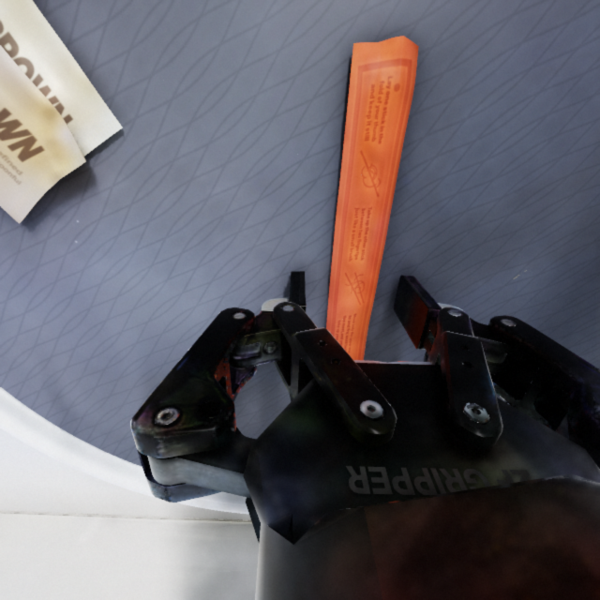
Q: Check: pixel (84, 530) nearer than 14 centimeters to camera?
A: No.
Q: Of the two, pixel (267, 379) and pixel (235, 218), which is closest to the camera?
A: pixel (235, 218)
Q: dist pixel (84, 530) to pixel (30, 257), in centimetres? Just the number.
A: 27
